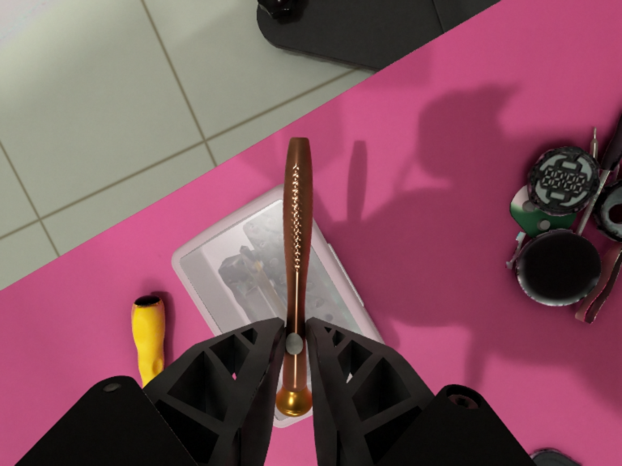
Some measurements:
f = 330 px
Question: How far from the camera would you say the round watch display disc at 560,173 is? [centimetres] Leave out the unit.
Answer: 16.2

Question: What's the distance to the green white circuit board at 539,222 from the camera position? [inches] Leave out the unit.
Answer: 6.7

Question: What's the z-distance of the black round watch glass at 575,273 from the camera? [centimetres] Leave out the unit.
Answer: 16.9

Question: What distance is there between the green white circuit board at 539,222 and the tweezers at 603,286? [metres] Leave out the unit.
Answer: 0.044

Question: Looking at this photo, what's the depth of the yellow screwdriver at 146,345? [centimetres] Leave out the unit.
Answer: 19.1

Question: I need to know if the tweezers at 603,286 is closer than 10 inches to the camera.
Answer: Yep

